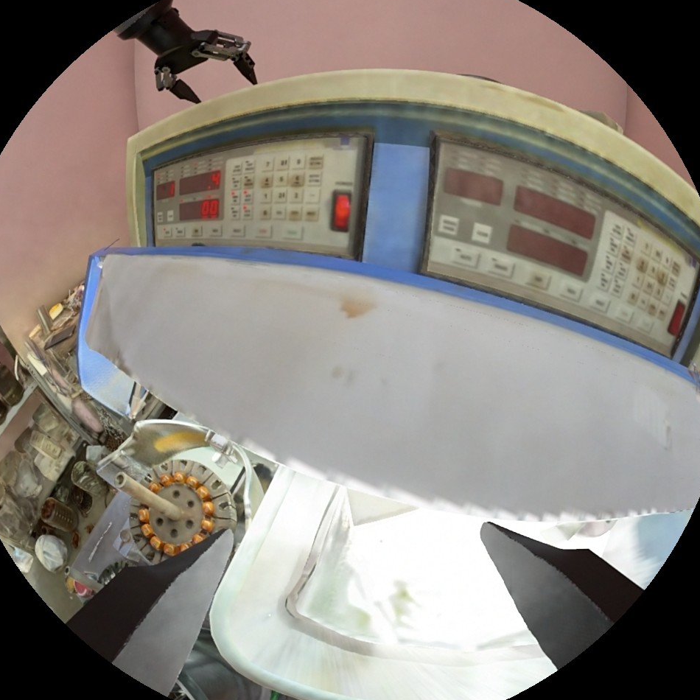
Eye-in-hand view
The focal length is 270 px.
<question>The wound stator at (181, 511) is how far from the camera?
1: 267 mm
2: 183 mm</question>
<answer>2</answer>
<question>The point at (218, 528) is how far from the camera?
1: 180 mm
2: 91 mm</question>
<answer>1</answer>
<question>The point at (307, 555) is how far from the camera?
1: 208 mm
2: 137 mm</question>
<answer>2</answer>
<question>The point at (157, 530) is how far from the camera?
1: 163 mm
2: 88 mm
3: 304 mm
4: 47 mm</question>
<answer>1</answer>
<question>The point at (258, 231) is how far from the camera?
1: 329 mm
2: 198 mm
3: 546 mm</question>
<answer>2</answer>
